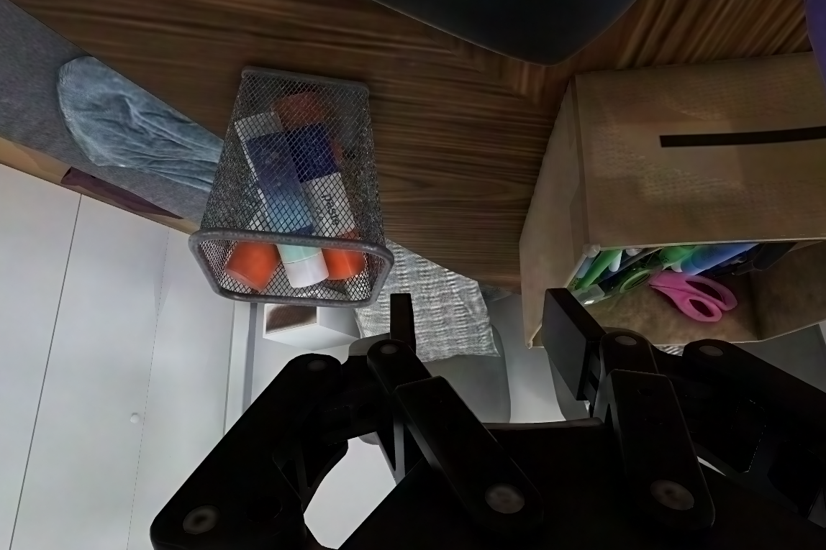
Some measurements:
Give the straight-line distance between the pink scissors @ (669, 284) and the tool tip. A rough figure will do. Answer in a sentence.
The distance separating the pink scissors @ (669, 284) from the fingertips is 34 centimetres.

Which is closer, the mesh cup @ (350, 115) or the surface at (134, 35), to the gripper fingertips? Answer in a sentence.
Between the mesh cup @ (350, 115) and the surface at (134, 35), my fingertips are closest to the mesh cup @ (350, 115).

Is the surface at (640, 158) on the left or right of the gripper as seen in the photo? Answer in a sentence.
Relative to my fingers, the surface at (640, 158) is on my right.

vertical offset, wrist-cam image, gripper line to the surface at (169, 37)
A rough figure will do. Answer in a sentence.
In the eye-in-hand camera, the up/down gap between the gripper's aim and the surface at (169, 37) is 10 centimetres up.

How much farther forward along the gripper's axis is the surface at (640, 158) than the fingertips? A rough figure will do. Answer in a sentence.
For the fingertips to be even with the surface at (640, 158), the arm must advance 9 centimetres.

Does the end effector have to travel left to line up with the surface at (169, 37)? Yes or no?
yes

How far should the end effector advance along its axis to be level with the surface at (169, 37)? A rough figure will do. Answer in a sentence.
Looking down the gripper's axis, the fingertips are behind the surface at (169, 37) by 12 centimetres.

